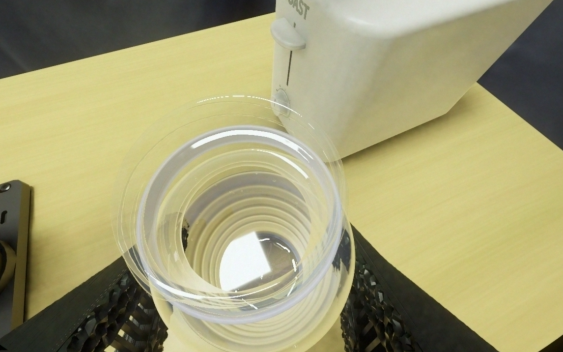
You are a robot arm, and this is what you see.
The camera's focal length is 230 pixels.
(1) In this image, is the clear ribbed container @ column 224, row 155 over 40 millimeters away from the camera?
Solution: Yes
(2) In this image, is point column 390, row 39 over 300 millimeters away from the camera?
Solution: No
(3) In this image, is point column 411, row 193 over 400 millimeters away from the camera?
Solution: No
